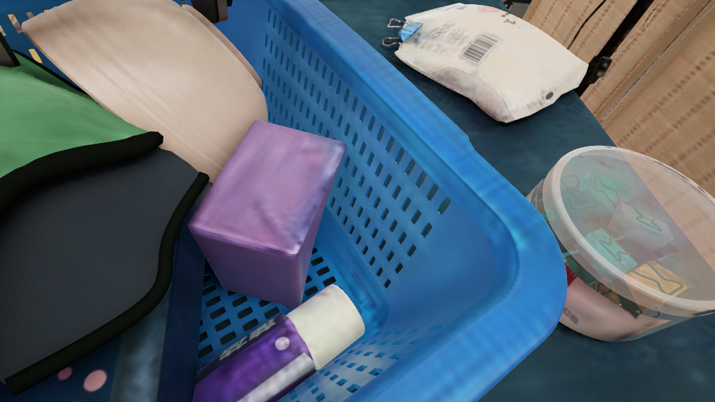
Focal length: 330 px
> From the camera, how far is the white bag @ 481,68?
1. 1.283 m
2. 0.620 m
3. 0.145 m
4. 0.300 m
4
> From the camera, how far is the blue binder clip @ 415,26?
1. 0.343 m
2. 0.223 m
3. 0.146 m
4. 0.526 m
1
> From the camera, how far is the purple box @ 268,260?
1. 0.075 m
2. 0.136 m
2
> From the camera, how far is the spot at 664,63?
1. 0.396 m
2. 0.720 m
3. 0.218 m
2
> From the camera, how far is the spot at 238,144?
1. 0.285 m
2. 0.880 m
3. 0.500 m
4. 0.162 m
4
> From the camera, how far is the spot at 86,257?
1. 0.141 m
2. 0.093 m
2
